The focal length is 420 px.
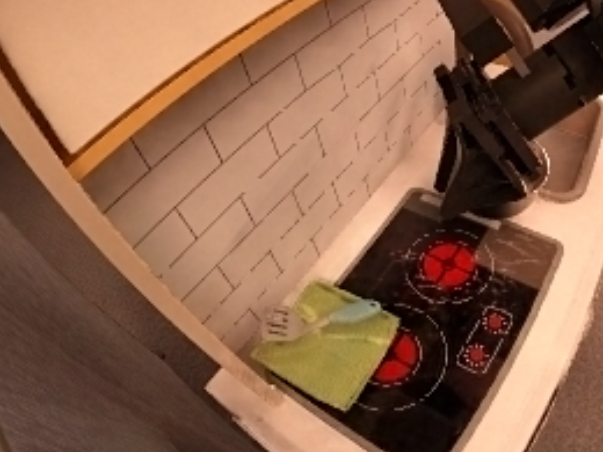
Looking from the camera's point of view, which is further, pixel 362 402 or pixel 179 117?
pixel 362 402

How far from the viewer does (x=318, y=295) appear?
42.3 cm

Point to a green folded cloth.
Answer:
[344, 369]

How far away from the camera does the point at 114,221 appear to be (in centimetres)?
26.1

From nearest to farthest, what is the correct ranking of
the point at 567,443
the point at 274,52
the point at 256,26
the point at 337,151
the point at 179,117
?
the point at 256,26
the point at 179,117
the point at 274,52
the point at 337,151
the point at 567,443

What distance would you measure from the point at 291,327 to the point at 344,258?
10.4 cm

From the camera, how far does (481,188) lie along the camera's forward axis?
0.315 metres

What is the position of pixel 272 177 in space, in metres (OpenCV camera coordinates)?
(-0.025, -0.041, 0.361)

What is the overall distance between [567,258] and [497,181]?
15.8 centimetres

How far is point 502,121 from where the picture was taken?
10.18 inches

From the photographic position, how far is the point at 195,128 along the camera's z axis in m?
0.282

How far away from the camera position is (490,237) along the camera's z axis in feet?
1.365

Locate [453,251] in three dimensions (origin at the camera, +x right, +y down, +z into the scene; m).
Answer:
(0.157, 0.028, 0.419)

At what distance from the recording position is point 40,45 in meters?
0.133

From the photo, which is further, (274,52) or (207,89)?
(274,52)

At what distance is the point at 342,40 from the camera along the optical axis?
356mm

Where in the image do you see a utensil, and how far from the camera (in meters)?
(344, 318), 0.386 meters

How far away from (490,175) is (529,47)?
0.180 m

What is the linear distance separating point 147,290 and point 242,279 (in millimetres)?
172
